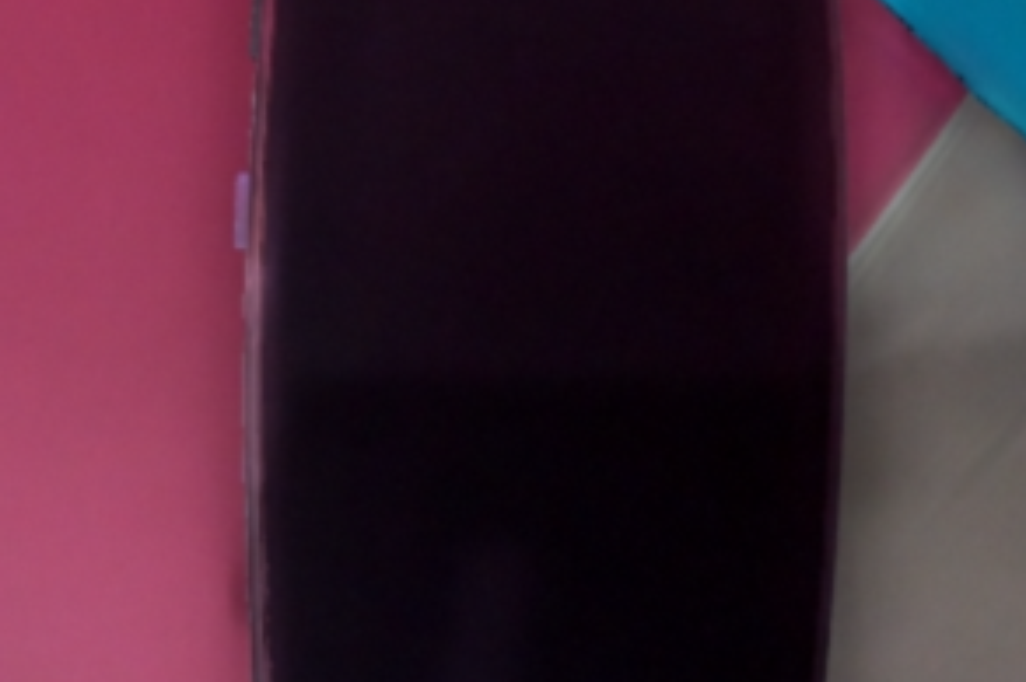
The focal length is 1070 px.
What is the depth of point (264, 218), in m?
0.14
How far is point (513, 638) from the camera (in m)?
0.14
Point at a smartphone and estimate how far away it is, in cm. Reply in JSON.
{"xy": [576, 515], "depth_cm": 14.0}
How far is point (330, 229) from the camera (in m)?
0.14
